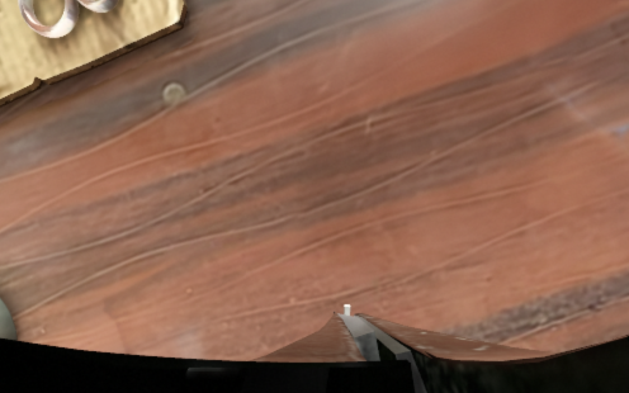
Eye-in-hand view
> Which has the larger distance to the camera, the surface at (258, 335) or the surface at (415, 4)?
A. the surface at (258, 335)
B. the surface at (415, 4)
A
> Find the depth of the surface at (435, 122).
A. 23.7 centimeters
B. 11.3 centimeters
B
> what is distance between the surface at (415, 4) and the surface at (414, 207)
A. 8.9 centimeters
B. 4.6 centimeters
A
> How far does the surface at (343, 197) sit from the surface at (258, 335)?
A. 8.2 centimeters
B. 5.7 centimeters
A
